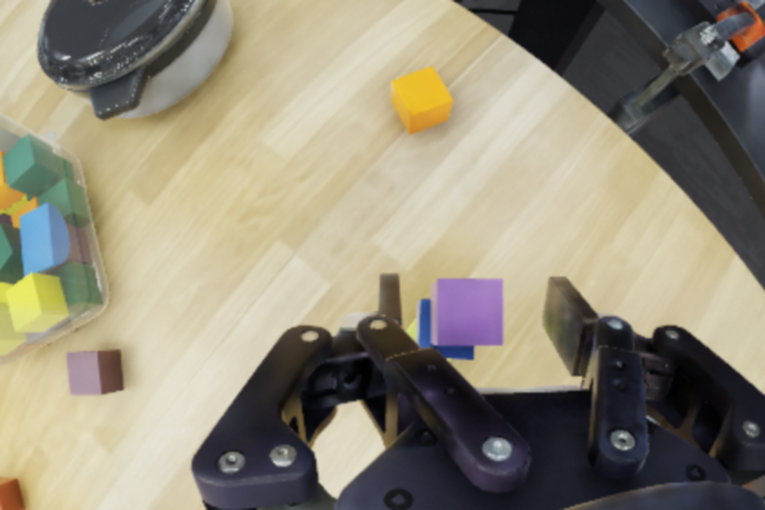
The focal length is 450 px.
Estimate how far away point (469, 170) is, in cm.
24.7
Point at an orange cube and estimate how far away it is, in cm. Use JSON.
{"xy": [422, 109], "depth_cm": 22.3}
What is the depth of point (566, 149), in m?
0.25
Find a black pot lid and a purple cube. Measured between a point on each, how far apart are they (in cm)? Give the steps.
Black pot lid: pixel (109, 28), depth ≈ 18.4 cm
Purple cube: pixel (462, 315), depth ≈ 16.7 cm
Gap across the image ≈ 23.4 cm
Depth gap = 18.4 - 16.7 = 1.7 cm
Straight-line distance = √(gap across the image² + depth gap²) = √(23.4² + 1.7²) = 23.5 cm
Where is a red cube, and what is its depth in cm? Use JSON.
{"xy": [9, 501], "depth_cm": 23.3}
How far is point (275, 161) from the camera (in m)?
0.25
